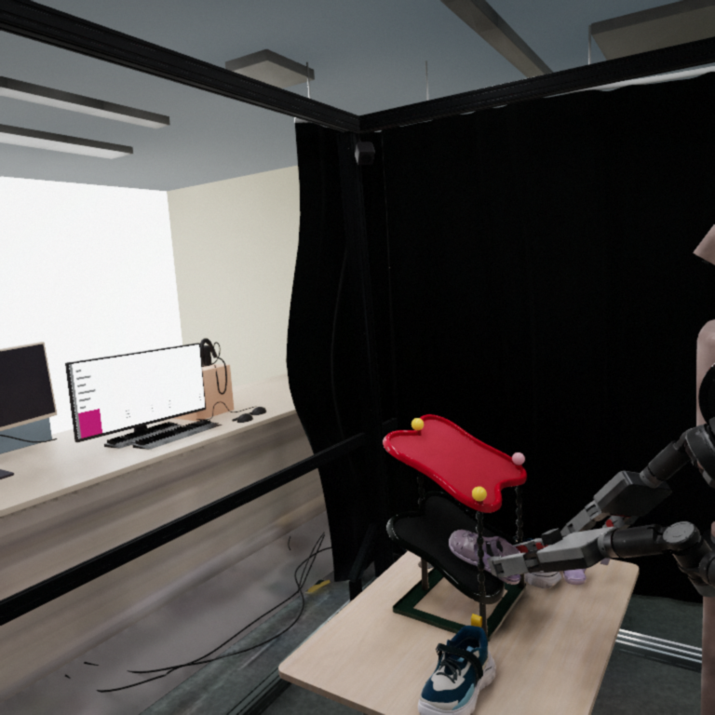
<question>distance camera the point at (93, 672)
Give it in meters. Leave out the unit.</question>
<answer>2.29</answer>
<question>Give me the range from the camera to the point at (535, 139). Give it in meters. Leave out the unit.</question>
<answer>2.36</answer>
<question>Depth-wise, how much farther is the point at (647, 132) than the point at (170, 524) in meters? Leave out the unit.</question>
<answer>0.50</answer>
<question>Relative to the camera, is the point at (445, 546) nearer than the point at (342, 219)?</question>
<answer>yes</answer>
<question>If I drew a straight line from the point at (424, 392) to the point at (170, 524), how long would it be in meters? Leave out the unit.</question>
<answer>1.40</answer>
<question>From the camera, how far is the point at (424, 392) in meters? Leave out the unit.</question>
<answer>2.81</answer>
